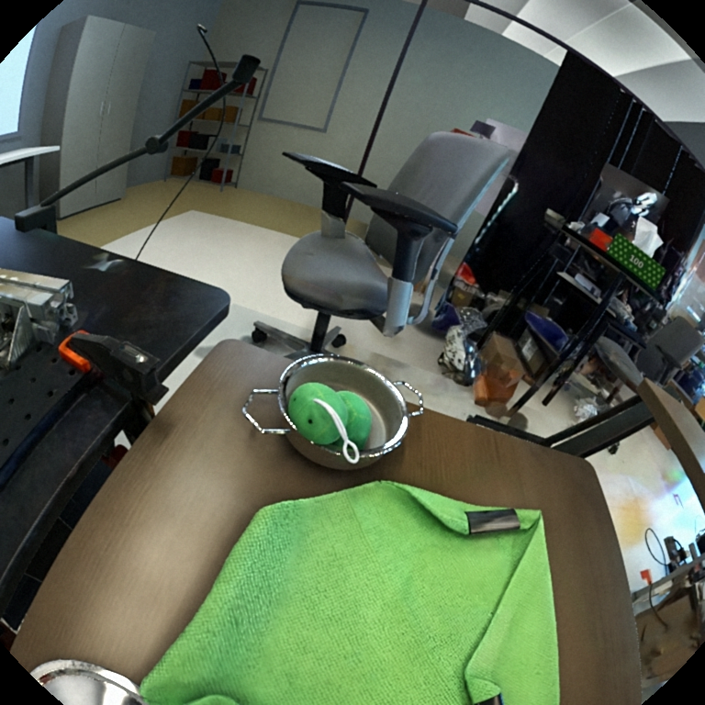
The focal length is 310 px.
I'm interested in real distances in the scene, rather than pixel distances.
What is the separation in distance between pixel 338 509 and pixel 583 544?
0.236 m

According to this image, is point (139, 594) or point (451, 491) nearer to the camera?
point (139, 594)

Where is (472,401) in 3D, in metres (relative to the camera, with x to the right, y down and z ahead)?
(0.618, 0.253, 1.527)

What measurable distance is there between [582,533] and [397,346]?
1.528 m

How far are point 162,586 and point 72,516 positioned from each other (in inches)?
27.01

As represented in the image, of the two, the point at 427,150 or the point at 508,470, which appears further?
the point at 427,150

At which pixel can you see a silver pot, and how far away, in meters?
[394, 414], 0.244 meters

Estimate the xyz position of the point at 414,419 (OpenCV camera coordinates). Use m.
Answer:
(0.055, 0.060, 0.271)

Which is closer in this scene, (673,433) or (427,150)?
(673,433)

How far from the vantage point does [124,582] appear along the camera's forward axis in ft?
0.330

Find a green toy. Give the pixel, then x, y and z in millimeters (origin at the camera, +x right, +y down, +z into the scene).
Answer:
(322,413), at (-17, 35, 179)

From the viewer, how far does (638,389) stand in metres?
0.221

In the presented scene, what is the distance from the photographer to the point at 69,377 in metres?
0.161

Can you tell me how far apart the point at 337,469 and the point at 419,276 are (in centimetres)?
85.1

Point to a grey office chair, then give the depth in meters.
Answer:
(316,261), 0.962 meters

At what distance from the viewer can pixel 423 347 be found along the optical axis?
1801 millimetres

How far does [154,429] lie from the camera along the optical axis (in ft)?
0.595

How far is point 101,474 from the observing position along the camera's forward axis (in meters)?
0.558

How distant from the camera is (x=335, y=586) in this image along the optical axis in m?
0.141

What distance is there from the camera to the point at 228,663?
3.41 inches
